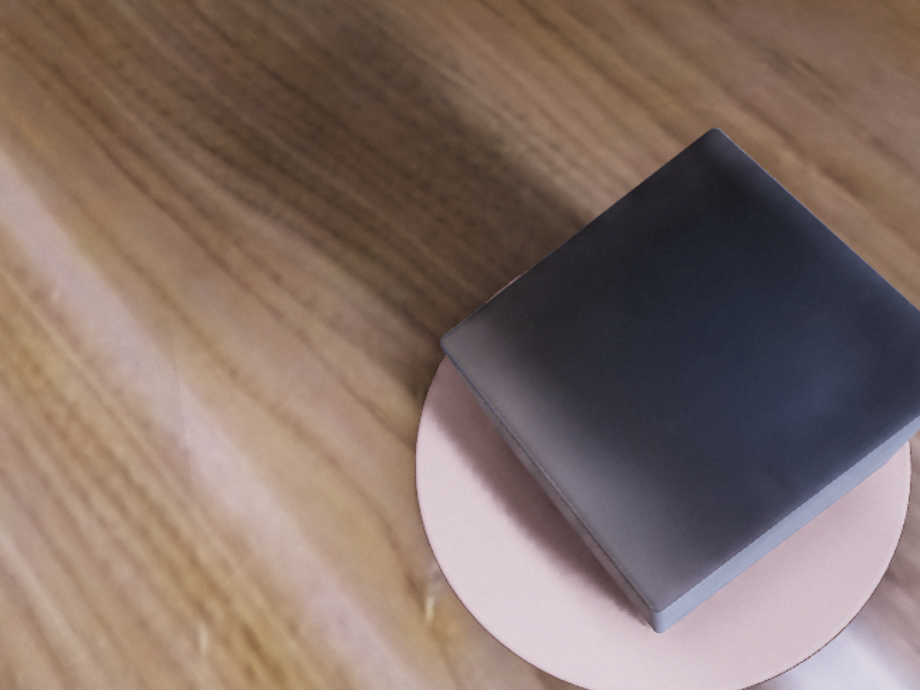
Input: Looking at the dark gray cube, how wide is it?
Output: Looks like 2.2 inches.
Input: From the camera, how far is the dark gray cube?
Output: Roughly 5.0 inches.
